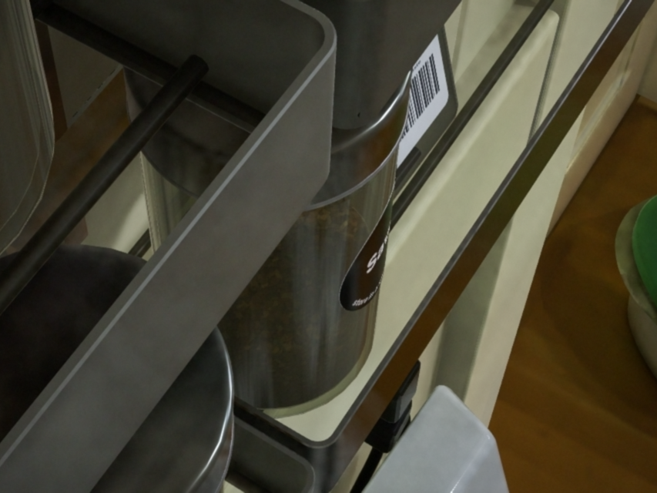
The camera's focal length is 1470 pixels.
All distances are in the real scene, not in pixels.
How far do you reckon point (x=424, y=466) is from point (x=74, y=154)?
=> around 0.421 m
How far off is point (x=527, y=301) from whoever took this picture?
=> around 1.924 m
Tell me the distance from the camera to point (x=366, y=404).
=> around 0.279 m
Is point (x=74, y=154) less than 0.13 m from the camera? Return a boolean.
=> false
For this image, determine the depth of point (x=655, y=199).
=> around 1.796 m
